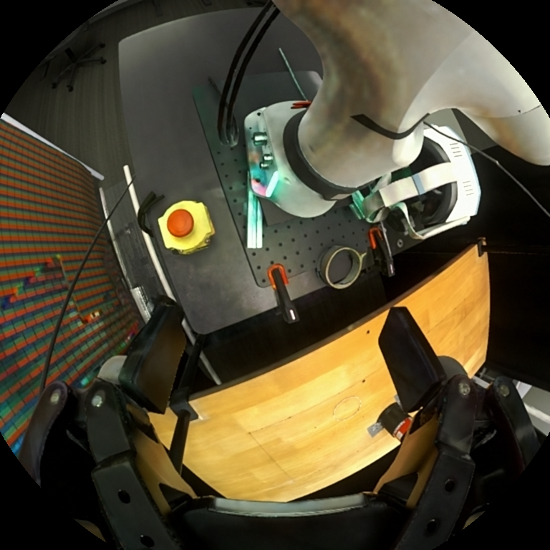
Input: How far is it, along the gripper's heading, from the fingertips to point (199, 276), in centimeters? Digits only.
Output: 24.9
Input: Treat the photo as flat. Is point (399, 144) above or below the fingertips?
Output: above
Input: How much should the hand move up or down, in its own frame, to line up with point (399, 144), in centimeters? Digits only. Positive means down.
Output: -7.9
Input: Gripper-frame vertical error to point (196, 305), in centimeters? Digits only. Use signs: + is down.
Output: 18.2
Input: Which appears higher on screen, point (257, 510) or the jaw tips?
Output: the jaw tips
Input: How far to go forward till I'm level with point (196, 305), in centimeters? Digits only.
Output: 22.5
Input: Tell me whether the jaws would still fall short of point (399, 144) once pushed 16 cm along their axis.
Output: no
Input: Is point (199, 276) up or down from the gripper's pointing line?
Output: down
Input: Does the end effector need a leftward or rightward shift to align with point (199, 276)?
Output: left
